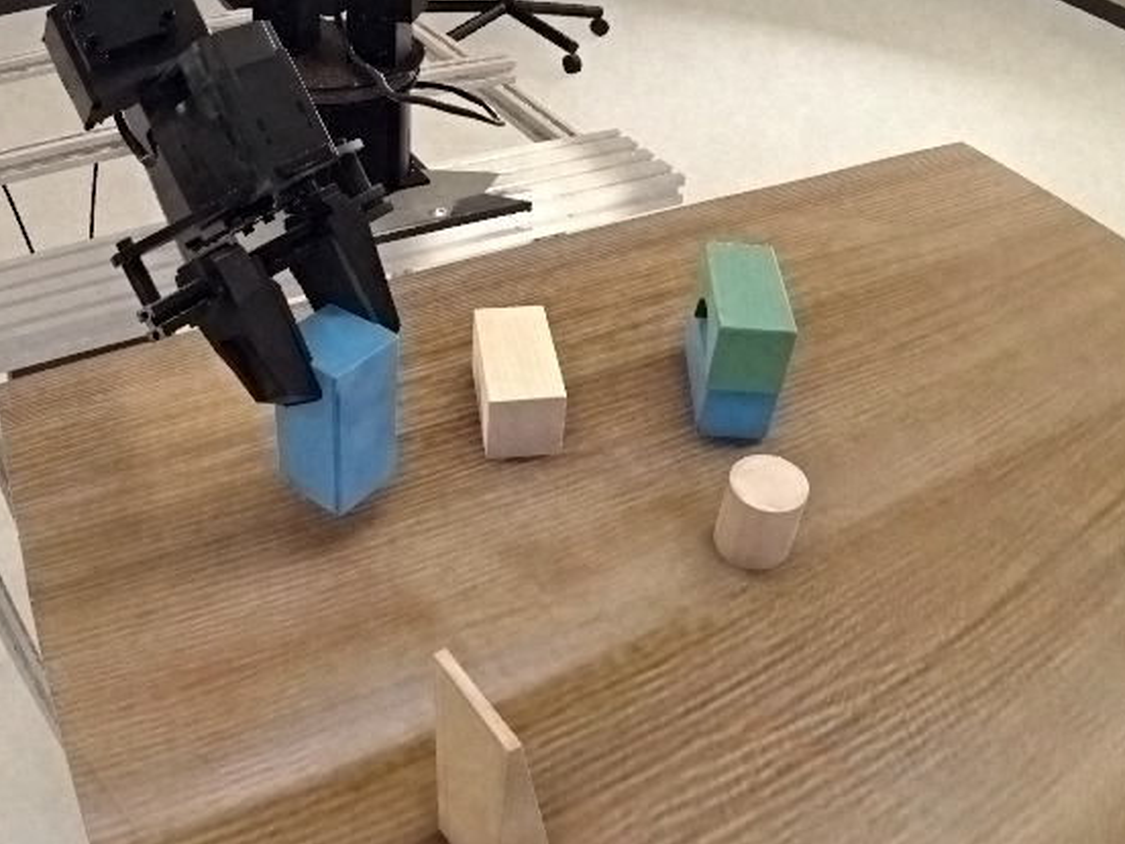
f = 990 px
**camera to the blue block seen at (316,445) distance pls
Answer in centimetres.**
31.2 centimetres.

**Of the green block seen at (755,353) and the natural wood wedge block seen at (492,834), which lies nearer to the camera?**
The natural wood wedge block.

**How much length does the natural wood cylinder have in centimetres?**
4.1 centimetres.

